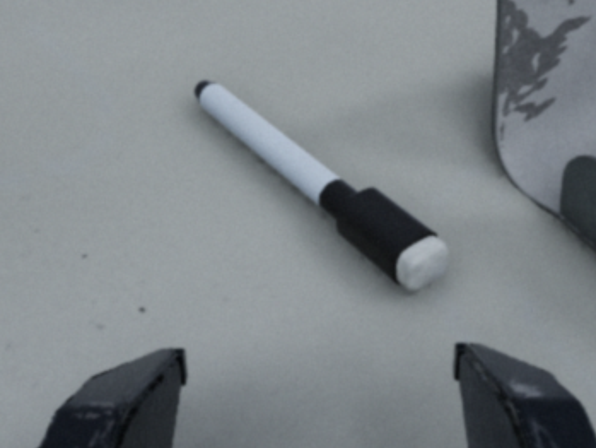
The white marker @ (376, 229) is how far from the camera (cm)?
It's 19.1 cm away.
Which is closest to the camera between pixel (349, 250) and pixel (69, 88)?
Pretty sure it's pixel (349, 250).
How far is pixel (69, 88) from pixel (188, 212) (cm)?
Approximately 8.7 cm.
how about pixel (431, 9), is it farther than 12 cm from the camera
Yes
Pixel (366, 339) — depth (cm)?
18.2 cm, roughly.
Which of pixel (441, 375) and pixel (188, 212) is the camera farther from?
The farther one is pixel (188, 212).
